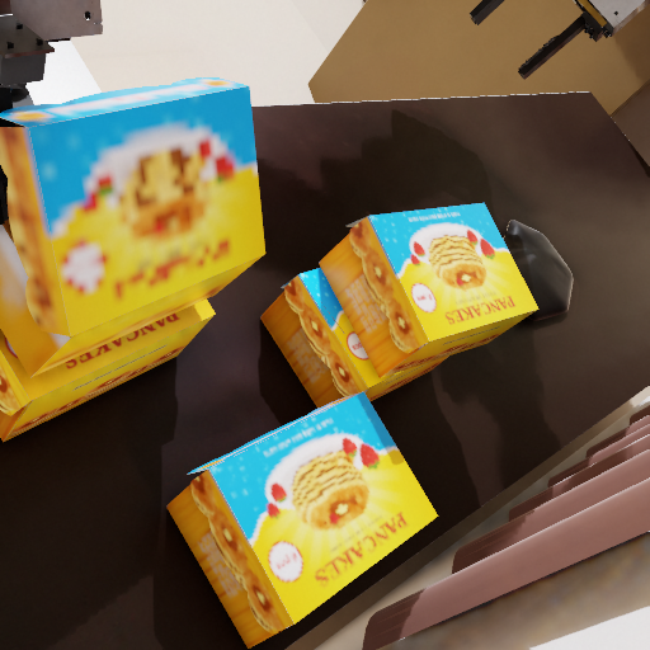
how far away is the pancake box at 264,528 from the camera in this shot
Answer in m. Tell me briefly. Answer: Estimated at 0.534 m.
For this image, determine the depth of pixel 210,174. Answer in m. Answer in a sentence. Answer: I'd say 0.504 m.
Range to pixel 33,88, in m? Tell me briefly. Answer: 1.255 m, roughly.
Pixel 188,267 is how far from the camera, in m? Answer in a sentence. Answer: Pixel 188,267 sits about 0.504 m away.
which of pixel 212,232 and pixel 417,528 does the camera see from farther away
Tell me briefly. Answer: pixel 417,528
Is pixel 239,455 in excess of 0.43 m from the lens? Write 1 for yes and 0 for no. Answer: 1
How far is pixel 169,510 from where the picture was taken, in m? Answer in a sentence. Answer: I'd estimate 0.581 m.
